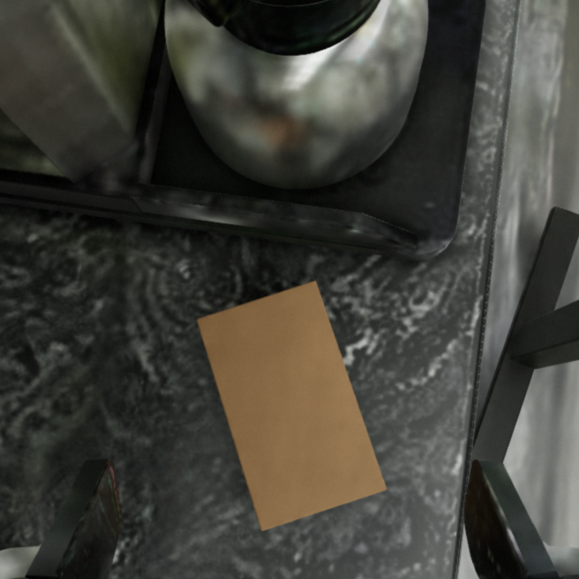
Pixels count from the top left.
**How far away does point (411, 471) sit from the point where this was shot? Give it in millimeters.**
408 millimeters.

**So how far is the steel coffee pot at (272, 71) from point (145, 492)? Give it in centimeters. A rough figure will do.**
29 centimeters.

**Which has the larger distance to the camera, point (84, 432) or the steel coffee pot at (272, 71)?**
Point (84, 432).

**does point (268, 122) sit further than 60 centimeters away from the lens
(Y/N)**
N.

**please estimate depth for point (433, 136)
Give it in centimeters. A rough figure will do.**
44 centimeters.

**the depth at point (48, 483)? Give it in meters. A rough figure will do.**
0.41 meters.

